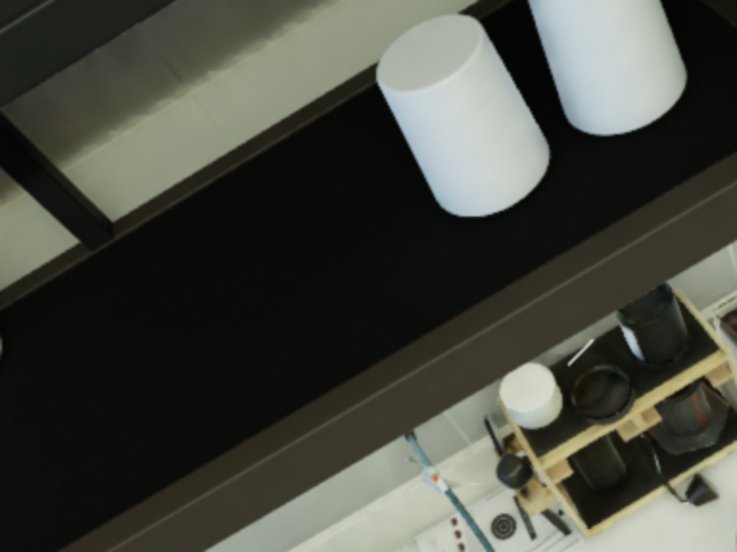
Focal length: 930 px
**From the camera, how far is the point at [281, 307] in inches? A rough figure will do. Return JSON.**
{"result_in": 27}

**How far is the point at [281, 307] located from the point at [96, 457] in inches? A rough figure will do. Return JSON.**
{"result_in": 6}

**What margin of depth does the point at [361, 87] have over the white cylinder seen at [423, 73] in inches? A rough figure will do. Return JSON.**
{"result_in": 9}

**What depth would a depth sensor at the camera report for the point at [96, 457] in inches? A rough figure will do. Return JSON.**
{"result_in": 27}

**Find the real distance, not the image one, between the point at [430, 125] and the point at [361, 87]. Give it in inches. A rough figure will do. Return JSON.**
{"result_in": 9}

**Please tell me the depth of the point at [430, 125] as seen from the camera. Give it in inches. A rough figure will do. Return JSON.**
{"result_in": 23}

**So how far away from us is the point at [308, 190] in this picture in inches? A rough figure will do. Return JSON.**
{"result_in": 30}

